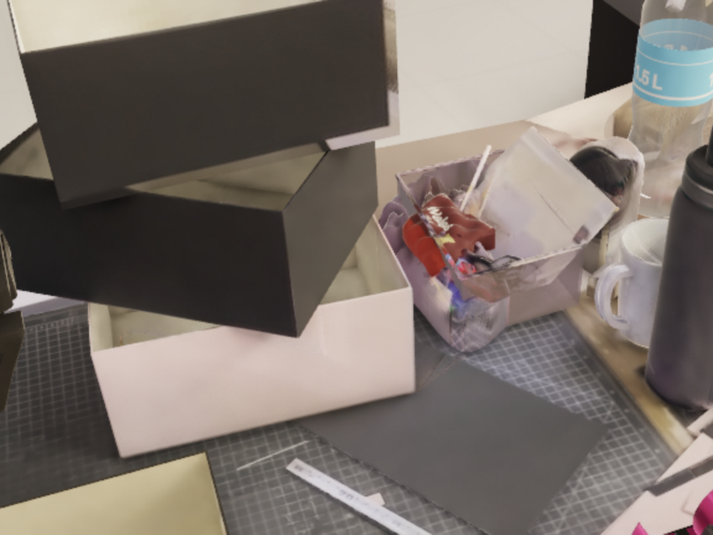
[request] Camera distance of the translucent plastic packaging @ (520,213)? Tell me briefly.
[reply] 988 mm from the camera.
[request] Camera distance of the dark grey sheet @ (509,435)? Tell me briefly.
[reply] 804 mm from the camera.
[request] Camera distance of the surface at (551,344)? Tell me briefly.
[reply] 897 mm from the camera.
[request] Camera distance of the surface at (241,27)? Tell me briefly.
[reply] 671 mm from the camera.
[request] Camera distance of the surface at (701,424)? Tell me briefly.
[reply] 800 mm from the camera.
